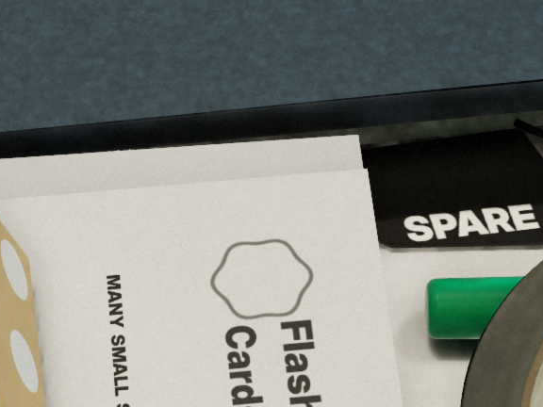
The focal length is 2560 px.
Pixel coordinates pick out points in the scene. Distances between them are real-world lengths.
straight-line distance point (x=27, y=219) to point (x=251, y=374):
5.0 centimetres
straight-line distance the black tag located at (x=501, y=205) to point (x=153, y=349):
9.0 centimetres
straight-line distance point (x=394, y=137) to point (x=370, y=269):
6.2 centimetres
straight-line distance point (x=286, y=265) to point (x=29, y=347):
5.0 centimetres
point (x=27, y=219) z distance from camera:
44.3 centimetres
